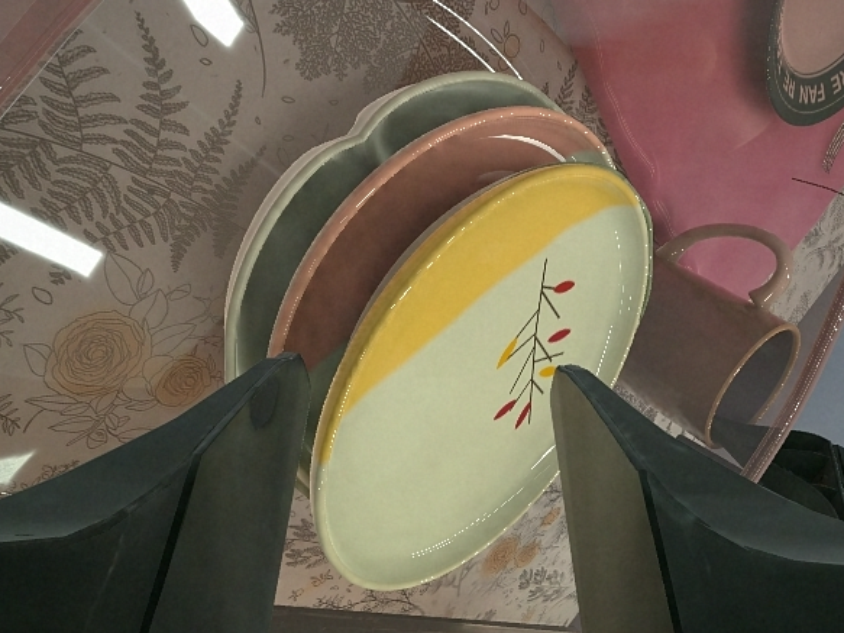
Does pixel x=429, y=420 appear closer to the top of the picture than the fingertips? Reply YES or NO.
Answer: NO.
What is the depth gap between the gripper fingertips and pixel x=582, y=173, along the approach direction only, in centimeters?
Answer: 15.7
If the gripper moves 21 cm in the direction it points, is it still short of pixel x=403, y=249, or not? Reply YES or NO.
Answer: NO.
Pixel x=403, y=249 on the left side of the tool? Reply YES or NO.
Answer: YES.
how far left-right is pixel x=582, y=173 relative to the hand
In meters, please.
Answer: 0.058 right
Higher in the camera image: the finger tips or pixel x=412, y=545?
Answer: The finger tips.
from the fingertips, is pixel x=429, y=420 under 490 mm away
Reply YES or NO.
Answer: YES.
